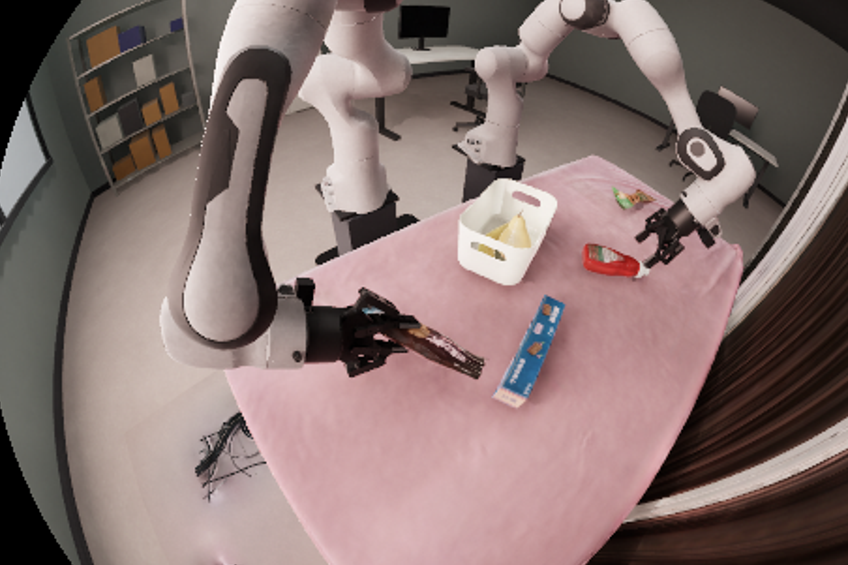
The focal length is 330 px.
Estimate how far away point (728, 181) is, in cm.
48.0
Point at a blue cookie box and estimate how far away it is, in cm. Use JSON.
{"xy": [509, 385], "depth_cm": 47.0}
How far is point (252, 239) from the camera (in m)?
0.22
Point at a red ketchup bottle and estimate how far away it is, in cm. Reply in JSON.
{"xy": [610, 258], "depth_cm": 72.6}
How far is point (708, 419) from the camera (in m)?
0.58
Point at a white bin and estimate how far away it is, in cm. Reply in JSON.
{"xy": [492, 201], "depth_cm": 78.5}
